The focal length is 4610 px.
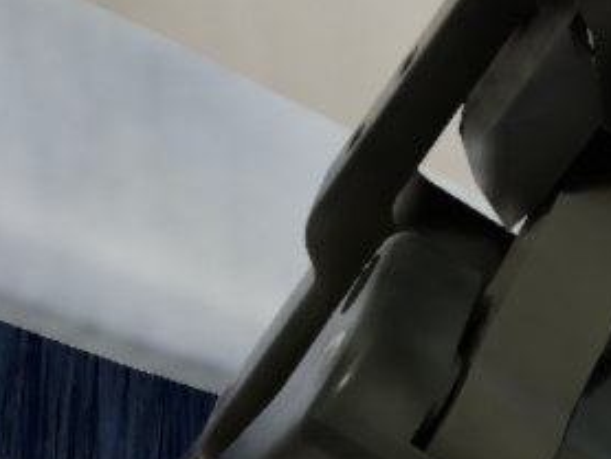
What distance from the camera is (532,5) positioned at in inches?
15.63

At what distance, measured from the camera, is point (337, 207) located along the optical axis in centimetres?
40.5

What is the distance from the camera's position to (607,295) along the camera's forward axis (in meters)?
0.37

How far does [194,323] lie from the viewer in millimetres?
495

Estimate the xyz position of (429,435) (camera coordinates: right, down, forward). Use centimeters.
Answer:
(1.0, 1.7, 37.2)

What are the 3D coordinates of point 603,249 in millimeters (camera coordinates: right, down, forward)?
(24, 2, 374)

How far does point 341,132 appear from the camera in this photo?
509 mm

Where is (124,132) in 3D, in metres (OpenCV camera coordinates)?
(-0.020, -0.011, 0.504)

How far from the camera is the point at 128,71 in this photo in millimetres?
509

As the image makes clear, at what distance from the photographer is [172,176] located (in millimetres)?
501

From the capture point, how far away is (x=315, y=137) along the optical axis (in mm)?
507

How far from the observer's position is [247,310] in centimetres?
49.5
